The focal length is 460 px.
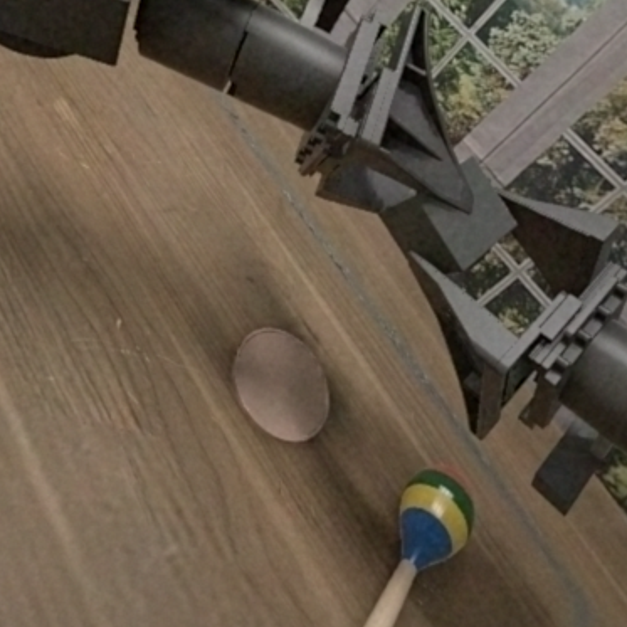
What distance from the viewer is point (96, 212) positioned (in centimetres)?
37.5

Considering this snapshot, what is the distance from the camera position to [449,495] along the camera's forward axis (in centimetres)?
39.0

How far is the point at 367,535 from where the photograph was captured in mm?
396

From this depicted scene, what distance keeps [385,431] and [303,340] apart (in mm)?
114

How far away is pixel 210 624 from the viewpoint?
0.991ft

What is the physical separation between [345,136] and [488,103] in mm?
540

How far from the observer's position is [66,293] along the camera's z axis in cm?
33.1

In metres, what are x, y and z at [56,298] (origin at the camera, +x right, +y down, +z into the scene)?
(-0.158, -0.020, 0.325)

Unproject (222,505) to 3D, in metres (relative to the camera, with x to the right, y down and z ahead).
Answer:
(-0.049, 0.105, 0.335)

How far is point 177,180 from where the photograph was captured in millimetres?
453

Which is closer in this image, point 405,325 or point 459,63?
point 405,325

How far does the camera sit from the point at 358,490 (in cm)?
41.2

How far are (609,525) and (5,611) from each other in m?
0.69

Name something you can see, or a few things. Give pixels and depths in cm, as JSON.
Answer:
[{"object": "pink round coaster", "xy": [271, 384], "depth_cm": 40.1}, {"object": "dark block", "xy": [416, 227], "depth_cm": 26.8}, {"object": "striped maraca", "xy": [434, 500], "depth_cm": 38.9}]

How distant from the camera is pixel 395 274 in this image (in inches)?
25.62

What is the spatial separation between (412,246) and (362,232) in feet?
1.23
